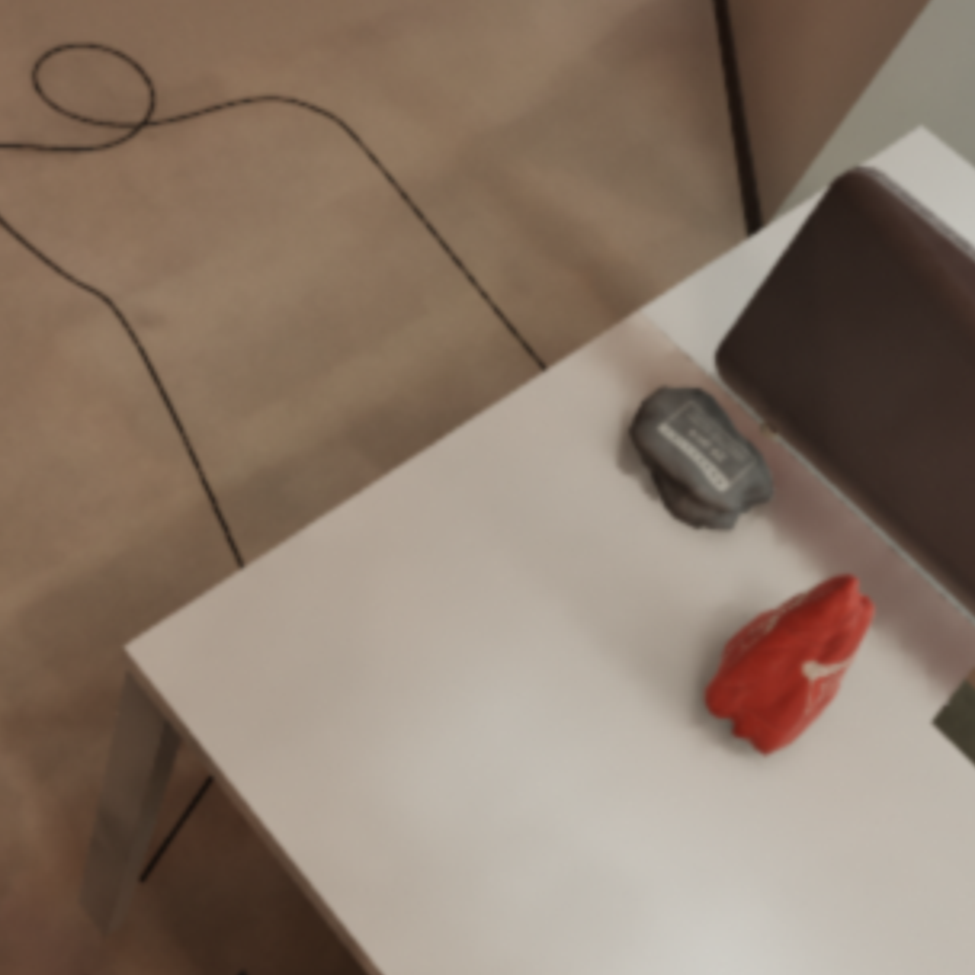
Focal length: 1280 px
<question>width of the red carrier bag at pixel x=768, y=700? Tell me briefly.</question>
<answer>9cm</answer>
<question>How much is the width of the crumpled grey bag at pixel x=732, y=479? Answer in a sentence.</question>
<answer>I'd say 10cm.</answer>
<question>Length of the crumpled grey bag at pixel x=732, y=479? Tell me briefly.</question>
<answer>Somewhere around 16cm.</answer>
<question>How far is the crumpled grey bag at pixel x=732, y=479 from where the picture was taken? Answer in a sentence.</question>
<answer>It's about 128cm away.</answer>
<question>From where this photo was taken, how far away is the red carrier bag at pixel x=768, y=700? Tell me briefly.</question>
<answer>About 110cm.</answer>
